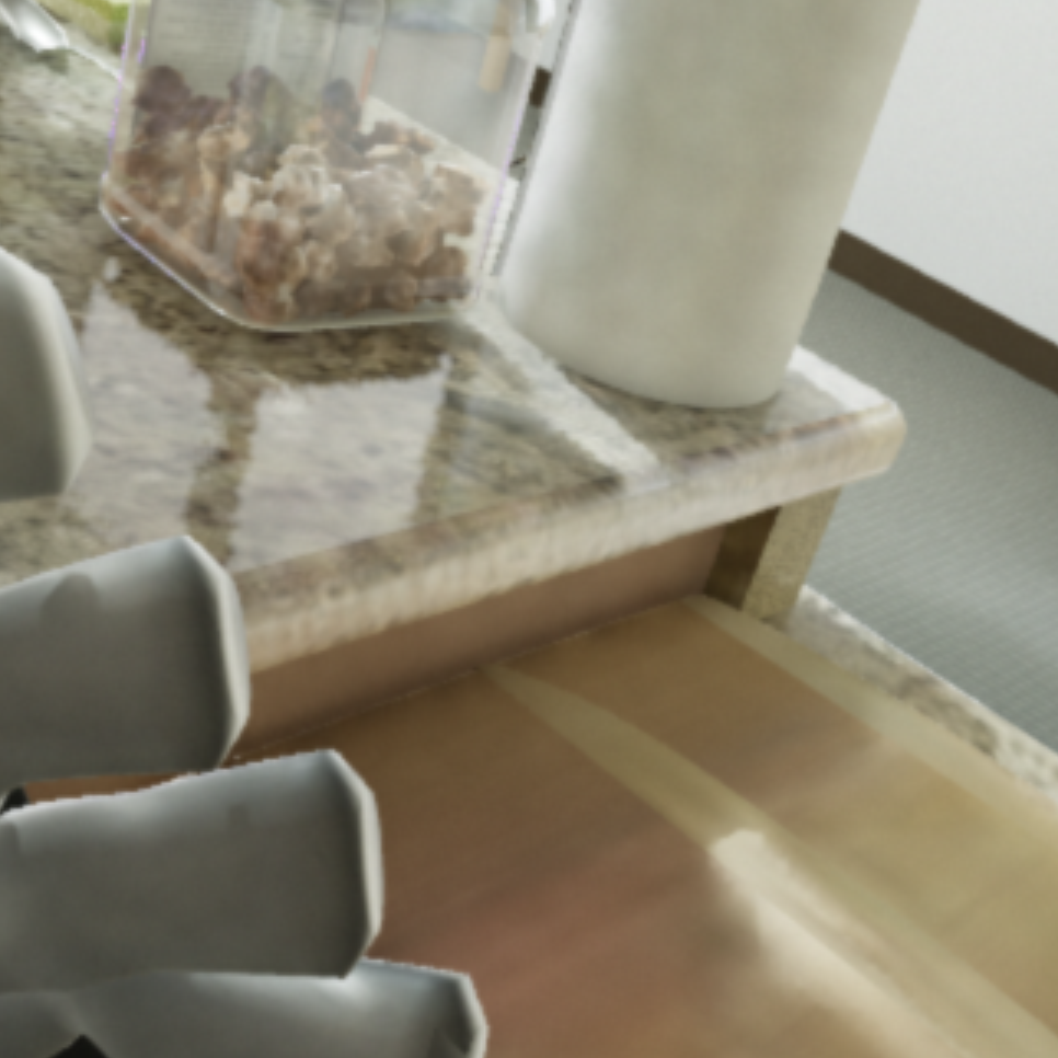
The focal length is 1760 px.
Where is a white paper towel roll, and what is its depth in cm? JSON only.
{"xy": [665, 159], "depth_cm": 66.9}
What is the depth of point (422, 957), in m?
0.54
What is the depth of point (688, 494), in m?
0.68
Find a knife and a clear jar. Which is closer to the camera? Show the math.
Knife: at (113, 865), depth ≈ 16.9 cm
Clear jar: at (343, 37), depth ≈ 60.2 cm
Comparison: 16.9 < 60.2
Answer: knife
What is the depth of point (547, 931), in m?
0.57
